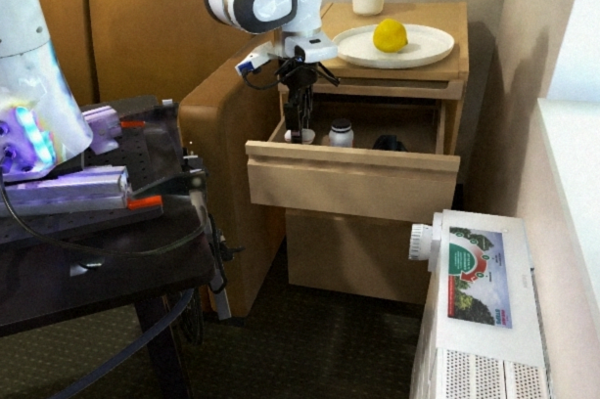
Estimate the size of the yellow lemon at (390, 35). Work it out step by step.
Physical size ≈ 7.0 cm
Edges: (390, 18), (390, 52)
Apparent size = 52 - 18 = 34 px
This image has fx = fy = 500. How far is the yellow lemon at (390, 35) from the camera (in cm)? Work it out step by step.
Depth = focal length · physical size / apparent size = 500 · 7.0 / 34 = 102.9 cm
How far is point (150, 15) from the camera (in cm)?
156.2
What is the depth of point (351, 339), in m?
1.386
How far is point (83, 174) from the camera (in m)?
0.638
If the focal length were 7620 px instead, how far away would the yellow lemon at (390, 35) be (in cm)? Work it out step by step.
Depth = focal length · physical size / apparent size = 7620 · 7.0 / 34 = 1568.8 cm
